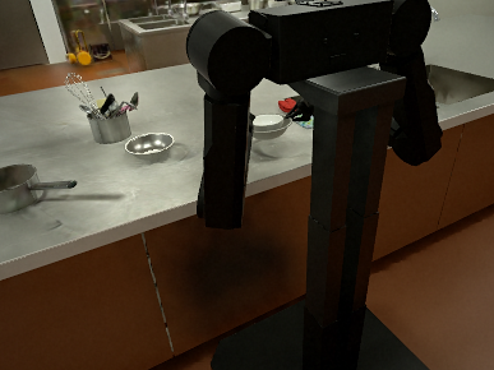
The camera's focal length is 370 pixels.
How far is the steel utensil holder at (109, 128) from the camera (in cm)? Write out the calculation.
Physical size ≈ 14.8 cm
Edges: (90, 129), (129, 126)
Size in pixels = √((129 - 90)² + (129 - 126)²) = 39 px
Depth = focal length · physical size / size in pixels = 370 · 14.8 / 39 = 140.4 cm
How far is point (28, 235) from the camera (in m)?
0.999
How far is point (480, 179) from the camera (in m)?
1.921
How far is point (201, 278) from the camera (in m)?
1.293
